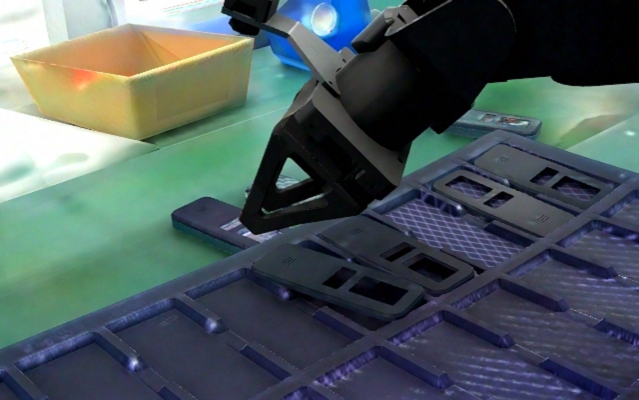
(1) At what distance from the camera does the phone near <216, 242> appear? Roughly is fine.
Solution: 74 cm
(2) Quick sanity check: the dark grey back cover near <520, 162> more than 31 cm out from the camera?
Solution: yes
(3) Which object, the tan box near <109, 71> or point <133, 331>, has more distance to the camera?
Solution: the tan box near <109, 71>
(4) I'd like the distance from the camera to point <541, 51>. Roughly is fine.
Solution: 44 cm
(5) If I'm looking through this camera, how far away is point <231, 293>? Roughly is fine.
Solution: 59 cm
